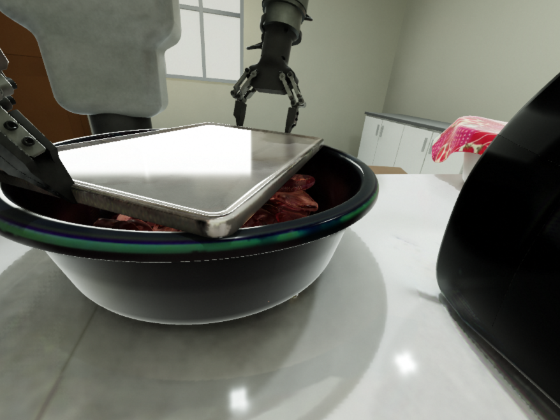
the depth at the metal scale pan at x=113, y=172 in inches? Answer in a sentence. Answer: The distance from the camera to the metal scale pan at x=113, y=172 is 8.1 inches.
The spot at pixel x=95, y=197 nearer to the lens than the spot at pixel x=121, y=139? Answer: yes
What distance is the spot at pixel x=521, y=256 from the camera at in inches? Answer in a sentence. Answer: The depth at the spot at pixel x=521, y=256 is 6.8 inches.
Which one's nearer, the spot at pixel x=129, y=102 or the spot at pixel x=247, y=310? Answer in a sentence. Answer: Measured from the camera, the closer of the spot at pixel x=129, y=102 and the spot at pixel x=247, y=310 is the spot at pixel x=247, y=310.
Which has the larger depth value, the spot at pixel x=226, y=148 or the spot at pixel x=293, y=268? Answer in a sentence. Answer: Between the spot at pixel x=226, y=148 and the spot at pixel x=293, y=268, the one lying at greater depth is the spot at pixel x=226, y=148.
